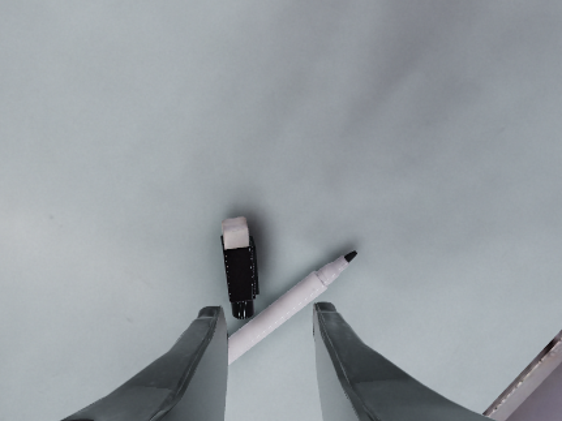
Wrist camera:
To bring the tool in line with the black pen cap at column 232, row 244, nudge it left.
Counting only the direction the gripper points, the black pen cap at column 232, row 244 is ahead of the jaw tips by 3.3 cm.
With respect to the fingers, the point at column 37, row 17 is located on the left.
